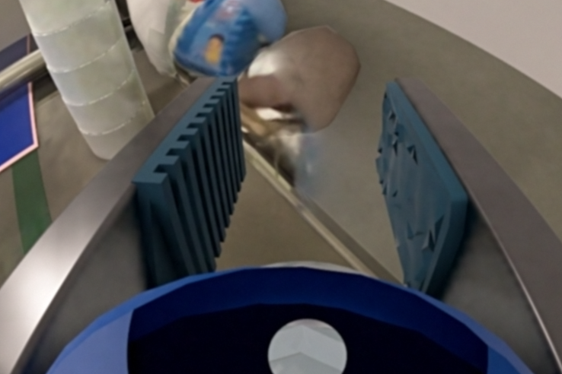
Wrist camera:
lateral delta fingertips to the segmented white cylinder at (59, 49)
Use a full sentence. The lateral shift required before the jaws line up with the segmented white cylinder at (59, 49) is 268mm to the left.
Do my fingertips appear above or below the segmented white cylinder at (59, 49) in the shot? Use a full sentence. In the shot, the fingertips are below the segmented white cylinder at (59, 49).
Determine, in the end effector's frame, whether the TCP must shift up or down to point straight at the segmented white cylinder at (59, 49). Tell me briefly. The gripper should go down.
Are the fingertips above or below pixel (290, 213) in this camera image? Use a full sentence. The fingertips appear above pixel (290, 213) in the camera image.
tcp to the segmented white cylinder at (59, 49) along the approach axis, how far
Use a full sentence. The approach-axis offset between the TCP and the segmented white cylinder at (59, 49) is 225mm.
